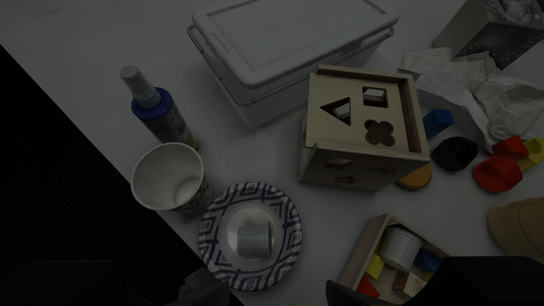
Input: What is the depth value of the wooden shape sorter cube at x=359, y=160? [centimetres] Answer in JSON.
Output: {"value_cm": 28.0}
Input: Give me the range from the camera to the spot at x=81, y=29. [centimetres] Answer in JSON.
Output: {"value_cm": 53.2}
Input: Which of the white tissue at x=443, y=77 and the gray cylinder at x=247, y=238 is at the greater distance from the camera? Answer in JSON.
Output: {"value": "white tissue"}
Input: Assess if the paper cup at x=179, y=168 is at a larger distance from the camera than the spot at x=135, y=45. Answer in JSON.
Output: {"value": false}
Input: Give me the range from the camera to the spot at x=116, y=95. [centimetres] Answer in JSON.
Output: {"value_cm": 45.5}
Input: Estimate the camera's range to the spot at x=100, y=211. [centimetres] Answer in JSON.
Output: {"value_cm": 101.9}
